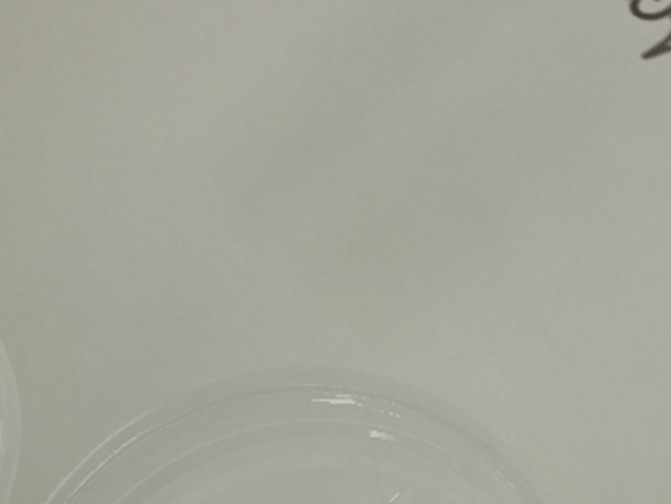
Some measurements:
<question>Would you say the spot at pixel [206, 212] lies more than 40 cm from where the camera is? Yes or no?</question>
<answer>No.</answer>
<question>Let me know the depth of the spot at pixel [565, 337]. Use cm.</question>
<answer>Around 22.4 cm.</answer>
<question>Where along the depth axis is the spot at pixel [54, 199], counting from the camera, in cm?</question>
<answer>Around 24.5 cm.</answer>
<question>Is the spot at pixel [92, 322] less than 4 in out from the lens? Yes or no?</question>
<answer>No.</answer>
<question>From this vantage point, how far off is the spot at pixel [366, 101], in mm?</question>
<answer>Around 250 mm.</answer>
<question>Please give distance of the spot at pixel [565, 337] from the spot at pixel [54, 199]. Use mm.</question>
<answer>Around 88 mm.</answer>
